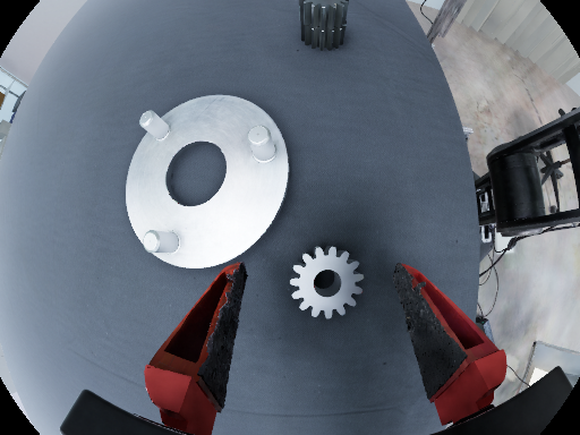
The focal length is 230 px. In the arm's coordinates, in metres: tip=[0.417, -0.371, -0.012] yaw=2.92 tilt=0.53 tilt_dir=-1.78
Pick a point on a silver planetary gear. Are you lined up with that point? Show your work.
Silver planetary gear: pixel (326, 296)
Going straight down, the gripper lands at: (317, 268)
Gap right in the image: about 0.004 m
Gap up in the image: about -0.014 m
Image right, in the arm's axes = (cos(yaw), sin(yaw)) = (cos(2.92), sin(2.92)) = (-0.976, 0.220)
Image up, in the arm's axes = (-sin(yaw), cos(yaw)) = (-0.220, -0.976)
Move = gap right * image right + gap up * image up = 0.004 * (-0.976, 0.220) + (-0.014) * (-0.220, -0.976) = (-0.001, 0.015) m
Target = tip + move = (0.417, -0.371) + (-0.001, 0.015) = (0.416, -0.356) m
Length of the move = sqrt((-0.001)^2 + 0.015^2) = 0.015 m
Lined up (within 0.02 m)? 0.015 < 0.02, so yes
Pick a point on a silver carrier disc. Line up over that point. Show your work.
Silver carrier disc: pixel (190, 245)
Going straight down, the gripper lands at: (317, 268)
Gap right in the image: about -0.086 m
Gap up in the image: about 0.012 m
Image right, in the arm's axes = (cos(yaw), sin(yaw)) = (cos(2.92), sin(2.92)) = (-0.976, 0.220)
Image up, in the arm's axes = (-sin(yaw), cos(yaw)) = (-0.220, -0.976)
Move = gap right * image right + gap up * image up = -0.086 * (-0.976, 0.220) + 0.012 * (-0.220, -0.976) = (0.081, -0.031) m
Target = tip + move = (0.417, -0.371) + (0.081, -0.031) = (0.498, -0.402) m
Length of the move = sqrt(0.081^2 + (-0.031)^2) = 0.087 m
Lined up before the move (within 0.02 m)? 0.087 >= 0.02, so no
